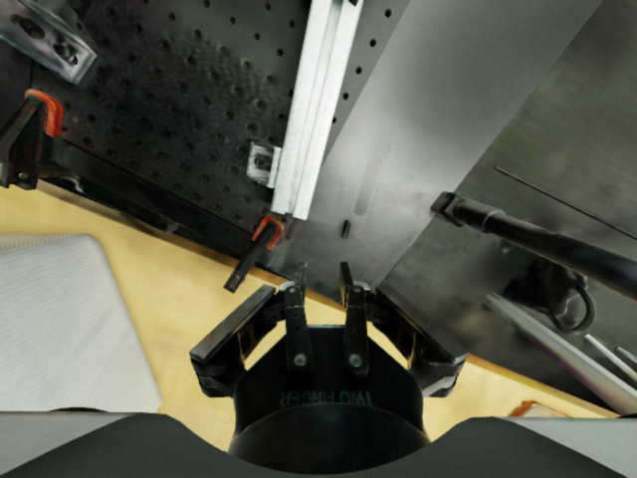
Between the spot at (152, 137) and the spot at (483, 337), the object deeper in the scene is the spot at (483, 337).
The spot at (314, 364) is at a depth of 9.9 centimeters.
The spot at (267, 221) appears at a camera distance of 25.0 centimeters.
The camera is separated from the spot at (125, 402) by 33.1 centimeters.
